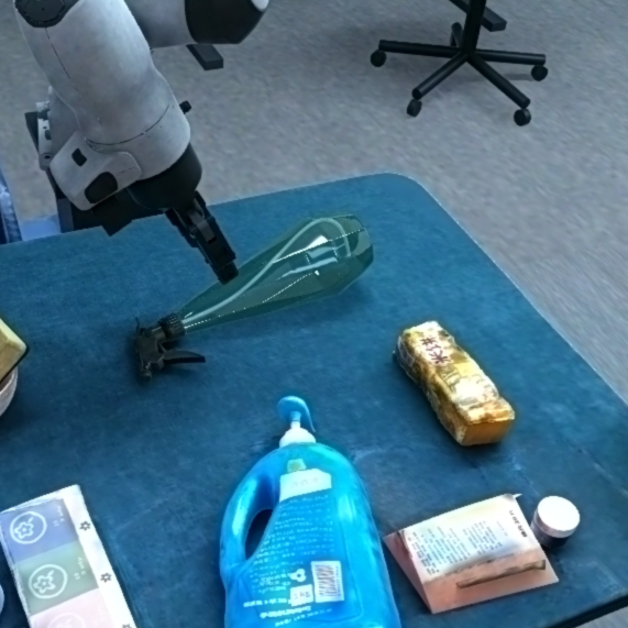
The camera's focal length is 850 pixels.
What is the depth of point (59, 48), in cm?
65.1
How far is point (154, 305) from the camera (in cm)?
101.3
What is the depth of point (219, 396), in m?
0.917
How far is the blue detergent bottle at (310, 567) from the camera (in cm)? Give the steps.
Real size ~ 13.6 cm
Edges: (225, 589), (382, 550)
Apparent size = sqrt((382 - 225)**2 + (589 - 550)**2) = 162 px
Distance from the camera = focal length * real size / apparent size = 850 * 13.6 / 162 = 71.4 cm
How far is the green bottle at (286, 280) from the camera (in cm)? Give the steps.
Real size ~ 19.8 cm
Edges: (227, 323), (363, 226)
Apparent size = sqrt((363 - 227)**2 + (323 - 226)**2) = 167 px
Distance from the camera = focal length * real size / apparent size = 850 * 19.8 / 167 = 100.8 cm
